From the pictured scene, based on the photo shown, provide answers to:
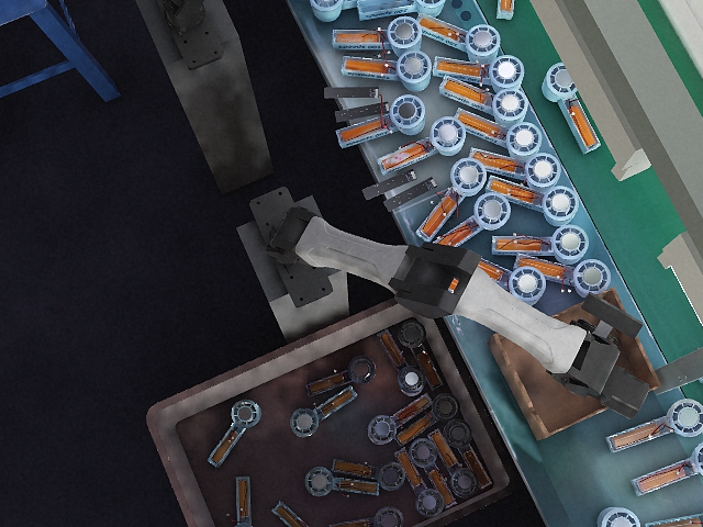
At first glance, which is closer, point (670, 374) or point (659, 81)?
point (659, 81)

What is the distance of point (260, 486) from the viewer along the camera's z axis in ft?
7.196

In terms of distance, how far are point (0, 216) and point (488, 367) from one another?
4.651ft

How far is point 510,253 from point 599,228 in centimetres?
16.3

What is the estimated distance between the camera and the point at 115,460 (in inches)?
96.37

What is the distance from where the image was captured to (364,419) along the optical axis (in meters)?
2.223

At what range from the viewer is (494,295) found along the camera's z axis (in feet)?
4.589

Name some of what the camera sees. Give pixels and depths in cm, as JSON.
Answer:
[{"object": "blue fan housing", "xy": [441, 132], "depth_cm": 173.8}]

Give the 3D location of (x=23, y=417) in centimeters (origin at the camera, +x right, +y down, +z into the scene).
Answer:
(-76.7, 36.1, 247.2)

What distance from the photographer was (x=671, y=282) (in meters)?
1.743

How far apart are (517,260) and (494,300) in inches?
14.34

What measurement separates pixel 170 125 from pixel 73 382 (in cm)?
67.3

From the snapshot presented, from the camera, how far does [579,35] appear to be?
0.827 metres

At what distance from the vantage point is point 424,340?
2260mm

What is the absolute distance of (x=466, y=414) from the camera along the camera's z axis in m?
2.161

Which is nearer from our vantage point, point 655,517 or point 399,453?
point 655,517

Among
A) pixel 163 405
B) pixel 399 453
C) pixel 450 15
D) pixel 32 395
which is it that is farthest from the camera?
pixel 32 395

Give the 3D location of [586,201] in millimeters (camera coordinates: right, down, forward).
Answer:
(397, -105, 1776)
